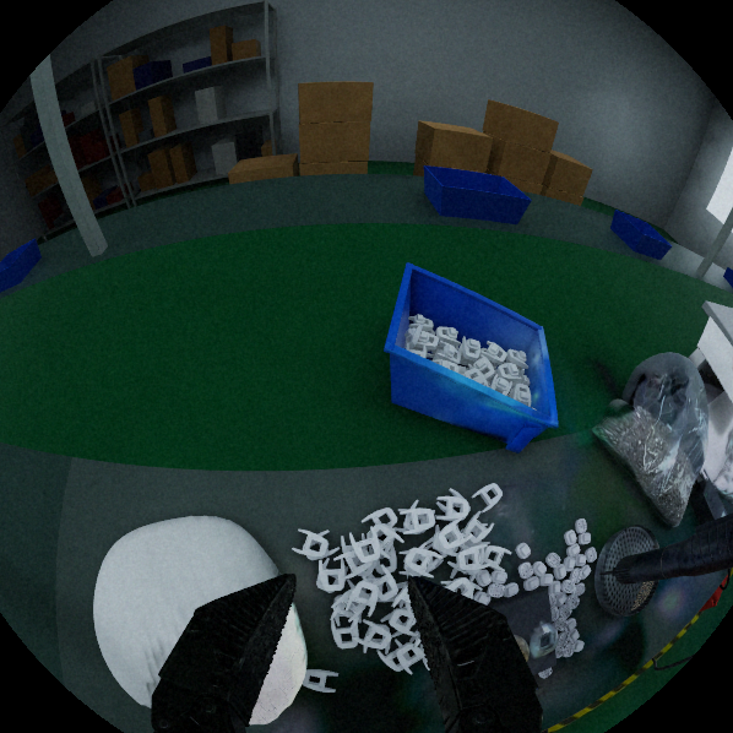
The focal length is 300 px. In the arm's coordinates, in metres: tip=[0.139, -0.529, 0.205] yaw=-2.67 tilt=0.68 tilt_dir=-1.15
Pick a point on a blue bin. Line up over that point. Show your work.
Blue bin: at (419, 374)
Where the gripper would land: (351, 568)
Offset right in the image: about 0.062 m
Offset up in the image: about 0.173 m
Image right, in the arm's axes = (cos(yaw), sin(yaw)) = (cos(-2.67), sin(-2.67)) = (-0.891, -0.454)
Image up, in the arm's axes = (-sin(yaw), cos(yaw)) = (0.454, -0.891)
Move = offset right * image right + offset up * image up = 0.062 * (-0.891, -0.454) + 0.173 * (0.454, -0.891) = (0.023, -0.182) m
Goal = tip + move = (0.139, -0.529) + (0.023, -0.182) = (0.162, -0.711) m
Length of the move = sqrt(0.023^2 + (-0.182)^2) = 0.183 m
Lined up to begin with (within 0.02 m)? 0.183 >= 0.02, so no
